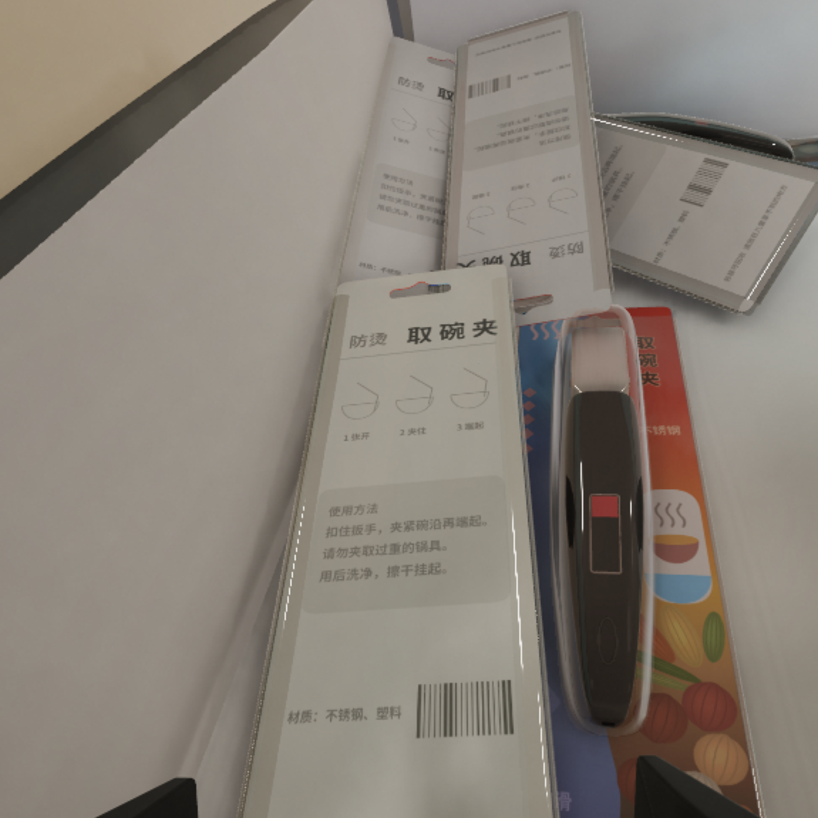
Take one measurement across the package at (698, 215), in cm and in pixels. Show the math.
True span ≈ 7.6 cm
Edge pixels: (680, 292), (716, 141)
Span in the image = √((716 - 680)² + (292 - 141)²) = 155 px
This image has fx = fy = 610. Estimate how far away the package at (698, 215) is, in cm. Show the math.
Depth = focal length × true span / span in the image = 610 × 7.6 / 155 = 29.9 cm
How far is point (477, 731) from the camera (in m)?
0.142
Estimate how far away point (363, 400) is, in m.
0.210
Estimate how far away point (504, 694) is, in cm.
14.6
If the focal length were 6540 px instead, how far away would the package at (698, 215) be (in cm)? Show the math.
Depth = focal length × true span / span in the image = 6540 × 7.6 / 155 = 320.7 cm
